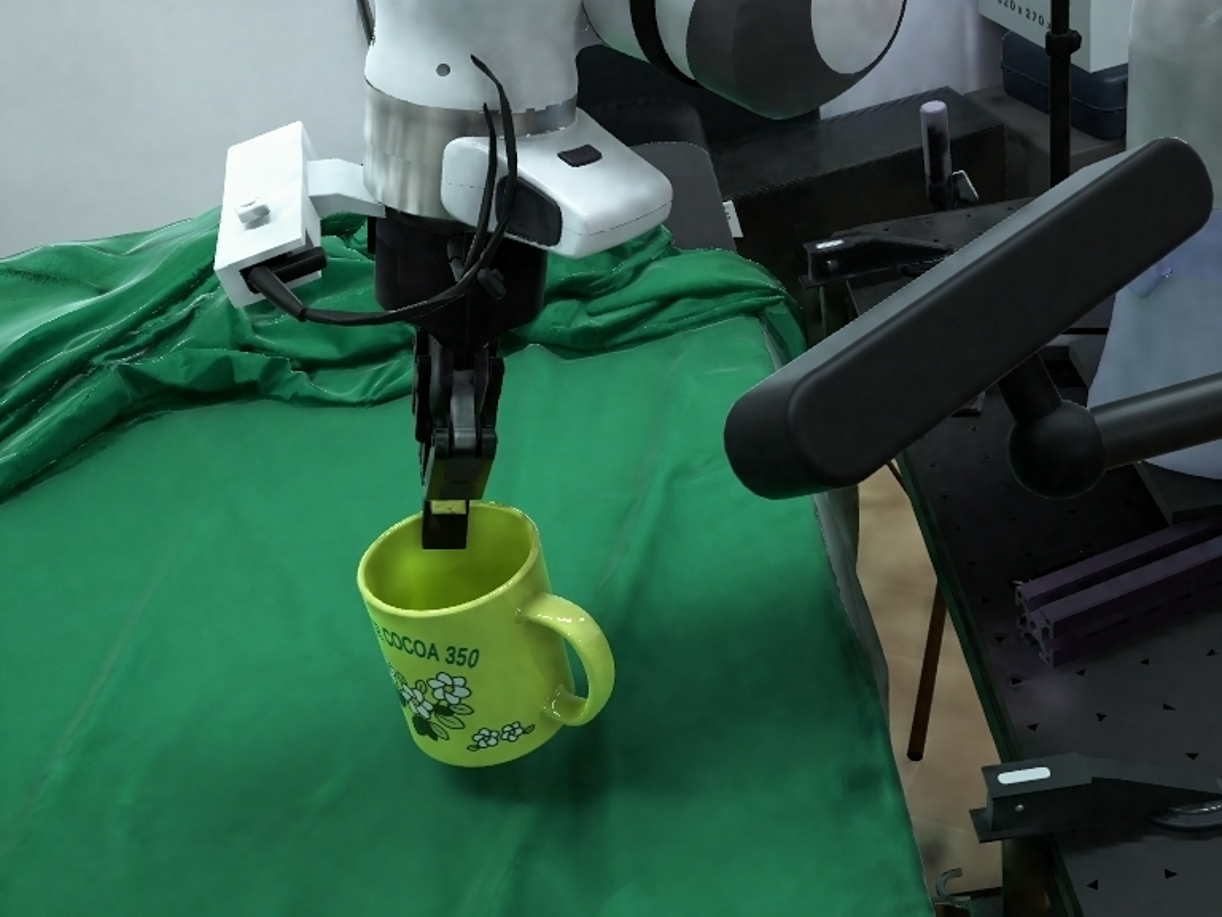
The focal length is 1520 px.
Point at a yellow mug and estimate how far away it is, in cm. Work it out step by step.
Location: (436, 632)
Edges: (386, 664), (566, 600)
Apparent size = sqrt((566 - 386)^2 + (664 - 600)^2) = 191 px
Actual size: about 9.2 cm
Distance from the camera = focal length * actual size / apparent size = 1520 * 9.2 / 191 = 73.2 cm
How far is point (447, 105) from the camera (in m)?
0.591
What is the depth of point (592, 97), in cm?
215.0
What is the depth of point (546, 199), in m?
0.587
